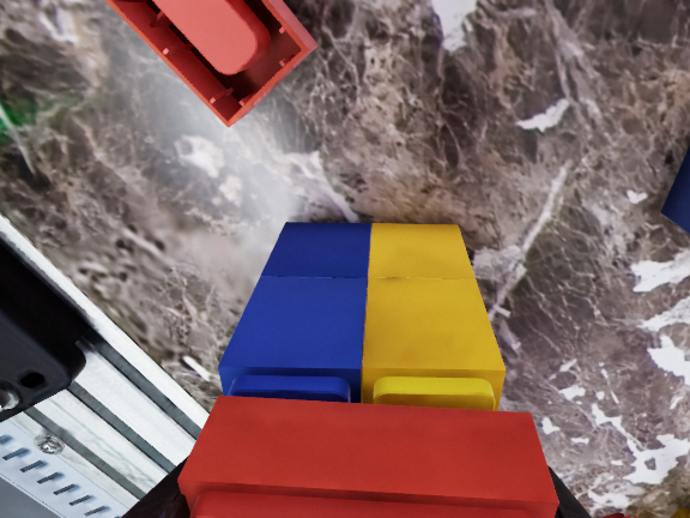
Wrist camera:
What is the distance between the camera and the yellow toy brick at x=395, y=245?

I'd estimate 151 mm.

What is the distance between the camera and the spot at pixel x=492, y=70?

I'd estimate 139 mm.

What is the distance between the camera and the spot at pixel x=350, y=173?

I'd estimate 159 mm.

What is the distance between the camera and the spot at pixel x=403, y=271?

I'd estimate 135 mm.

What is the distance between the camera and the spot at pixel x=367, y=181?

I'd estimate 160 mm.

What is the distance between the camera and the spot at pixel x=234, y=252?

I'd estimate 179 mm.

